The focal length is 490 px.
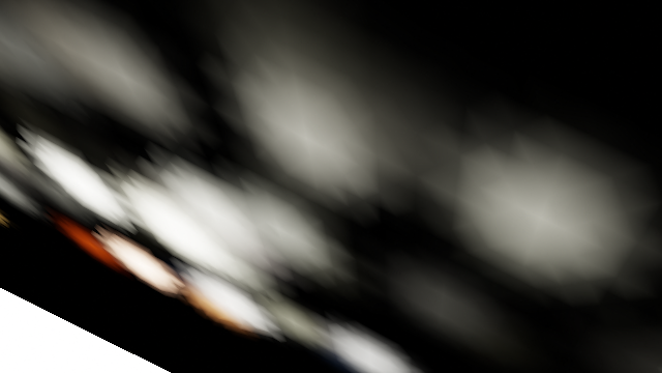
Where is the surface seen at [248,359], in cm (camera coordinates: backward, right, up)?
(-96.0, -16.1, -33.8)

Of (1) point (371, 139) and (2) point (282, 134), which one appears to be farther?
(2) point (282, 134)

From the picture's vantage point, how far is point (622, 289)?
34.5 cm

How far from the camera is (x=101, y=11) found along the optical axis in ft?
1.216

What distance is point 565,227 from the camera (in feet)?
1.065

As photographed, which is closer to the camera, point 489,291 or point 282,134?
point 282,134

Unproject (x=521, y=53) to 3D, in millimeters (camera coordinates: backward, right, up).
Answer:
(-248, 97, 68)

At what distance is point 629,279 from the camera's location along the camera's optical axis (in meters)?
0.334

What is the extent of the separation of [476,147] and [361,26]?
0.104 m

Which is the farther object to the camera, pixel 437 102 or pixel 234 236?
pixel 234 236

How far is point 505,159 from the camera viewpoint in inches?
11.97

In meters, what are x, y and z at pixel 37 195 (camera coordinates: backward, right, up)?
(-0.779, -0.467, -0.014)

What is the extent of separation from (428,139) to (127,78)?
267mm

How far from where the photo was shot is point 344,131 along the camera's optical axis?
35.0cm

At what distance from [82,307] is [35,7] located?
45.31 inches

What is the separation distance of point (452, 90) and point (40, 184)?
0.679m

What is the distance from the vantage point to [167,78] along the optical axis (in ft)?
1.301

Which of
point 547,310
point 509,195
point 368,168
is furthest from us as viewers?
point 547,310

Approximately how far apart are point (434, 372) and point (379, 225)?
0.281 m

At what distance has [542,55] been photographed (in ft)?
0.802

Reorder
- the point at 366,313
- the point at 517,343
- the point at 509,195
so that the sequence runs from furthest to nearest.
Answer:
the point at 366,313, the point at 517,343, the point at 509,195

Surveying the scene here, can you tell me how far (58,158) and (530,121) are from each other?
57.8 centimetres

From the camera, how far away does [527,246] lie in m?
0.355
